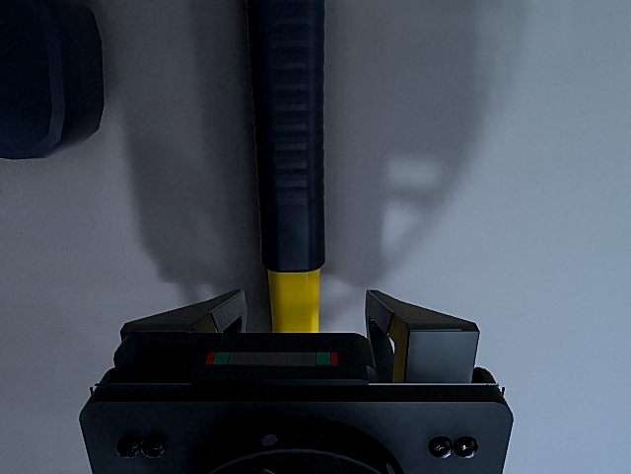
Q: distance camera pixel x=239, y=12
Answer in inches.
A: I'd say 7.0 inches.
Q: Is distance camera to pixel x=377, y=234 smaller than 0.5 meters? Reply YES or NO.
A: YES
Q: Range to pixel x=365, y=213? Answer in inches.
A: Maybe 8.2 inches.
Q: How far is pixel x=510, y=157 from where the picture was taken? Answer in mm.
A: The camera is 199 millimeters from pixel x=510, y=157.
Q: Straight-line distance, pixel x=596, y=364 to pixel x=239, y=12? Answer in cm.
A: Somewhere around 24.3 centimeters.
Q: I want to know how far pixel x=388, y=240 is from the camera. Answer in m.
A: Approximately 0.214 meters.
